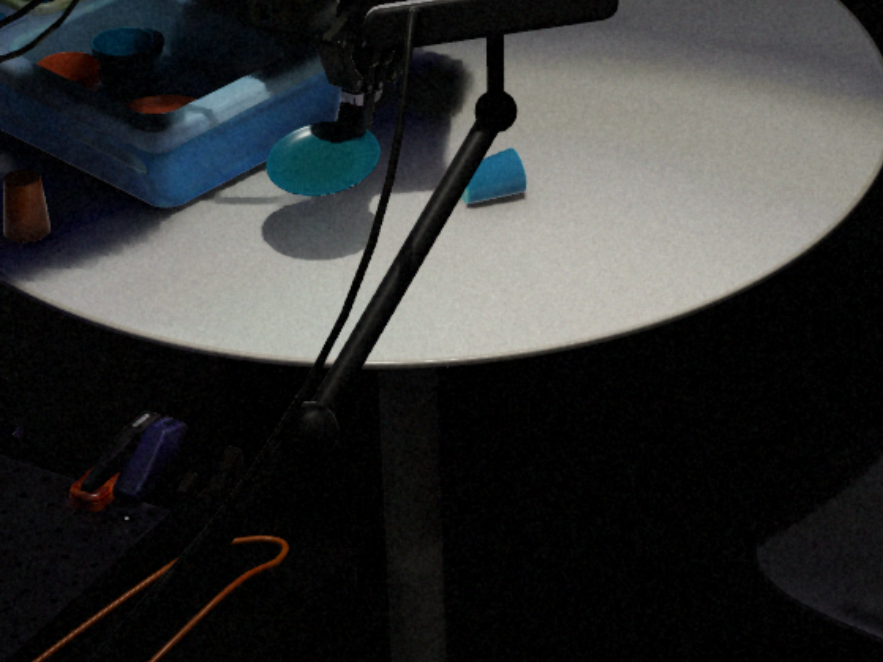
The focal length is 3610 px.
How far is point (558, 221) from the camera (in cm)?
309.7
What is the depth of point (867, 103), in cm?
326.8
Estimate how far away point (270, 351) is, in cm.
292.9
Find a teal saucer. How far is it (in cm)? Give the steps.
Location: (307, 158)
Edge pixels: (267, 158), (378, 158)
Size in pixels = 378 - 267 = 111 px
Real size: about 9.6 cm
Distance from the camera = focal length * real size / size in pixels = 3610 * 9.6 / 111 = 312.2 cm
